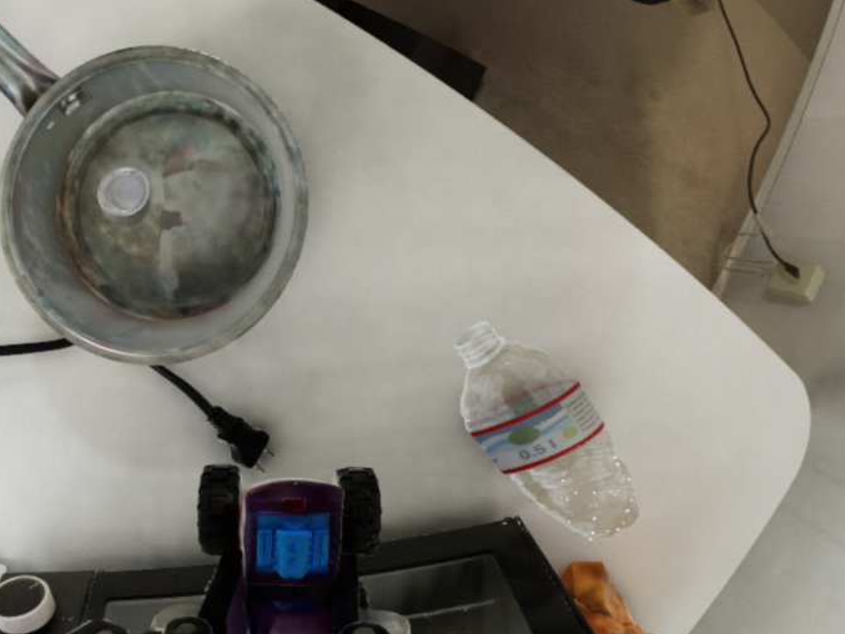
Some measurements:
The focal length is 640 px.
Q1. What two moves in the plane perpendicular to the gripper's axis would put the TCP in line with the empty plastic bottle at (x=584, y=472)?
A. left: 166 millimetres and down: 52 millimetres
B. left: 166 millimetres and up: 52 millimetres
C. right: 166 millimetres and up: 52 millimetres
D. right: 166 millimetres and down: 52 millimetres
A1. D.

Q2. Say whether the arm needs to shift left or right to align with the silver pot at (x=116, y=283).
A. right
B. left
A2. B.

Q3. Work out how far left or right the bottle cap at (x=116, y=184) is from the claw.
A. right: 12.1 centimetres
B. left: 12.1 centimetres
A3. B.

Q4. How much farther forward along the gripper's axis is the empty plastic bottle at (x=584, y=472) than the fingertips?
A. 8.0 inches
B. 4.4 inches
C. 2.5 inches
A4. A.

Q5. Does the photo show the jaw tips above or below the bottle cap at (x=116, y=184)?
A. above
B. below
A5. B.

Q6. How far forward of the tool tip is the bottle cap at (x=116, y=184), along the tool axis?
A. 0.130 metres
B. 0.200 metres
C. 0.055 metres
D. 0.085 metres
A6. B.

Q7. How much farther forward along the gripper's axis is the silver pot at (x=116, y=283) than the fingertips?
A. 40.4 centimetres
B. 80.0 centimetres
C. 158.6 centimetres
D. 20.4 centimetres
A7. D.

